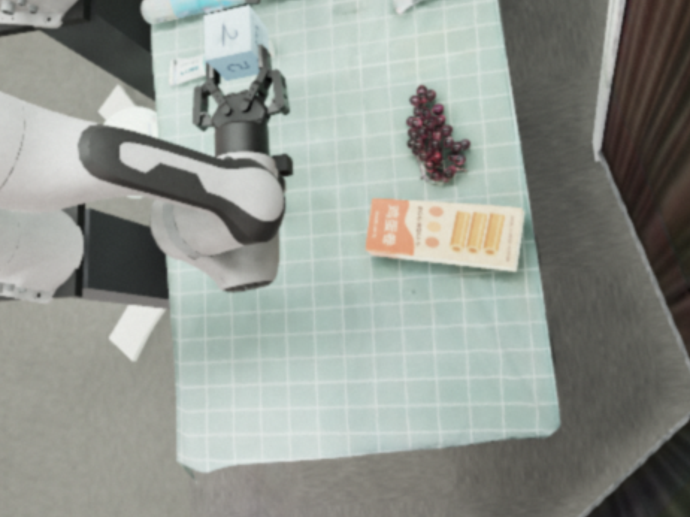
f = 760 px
the blue numbered cube located at (x=227, y=50) depth value ... 1043 mm
Euclidean distance the blue numbered cube located at (x=227, y=50) to the spot at pixel (x=510, y=189) ... 454 mm
deeper object, the spot at pixel (x=248, y=141) vs the spot at pixel (x=619, y=123) ... the spot at pixel (x=619, y=123)
the biscuit box located at (x=411, y=229) distance to camera ... 1105 mm
farther from viewpoint the spot at pixel (x=274, y=108) vs the spot at pixel (x=141, y=253) ... the spot at pixel (x=141, y=253)
